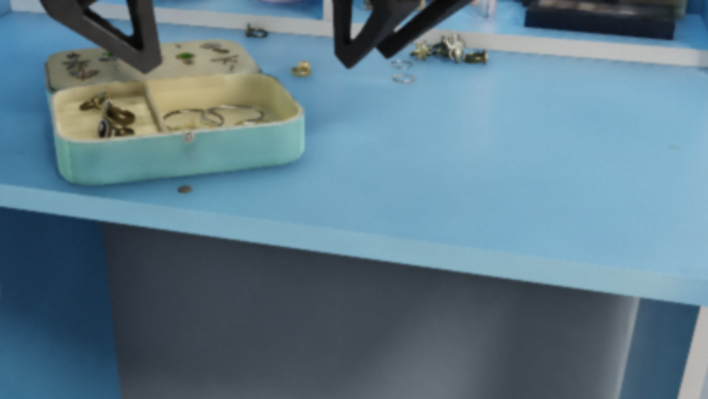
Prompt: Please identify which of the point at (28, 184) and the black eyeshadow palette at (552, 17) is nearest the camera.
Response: The point at (28, 184)

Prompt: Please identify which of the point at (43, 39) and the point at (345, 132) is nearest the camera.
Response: The point at (345, 132)

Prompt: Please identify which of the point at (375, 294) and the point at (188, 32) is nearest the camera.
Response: The point at (188, 32)

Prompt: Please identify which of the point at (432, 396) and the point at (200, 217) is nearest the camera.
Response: The point at (200, 217)

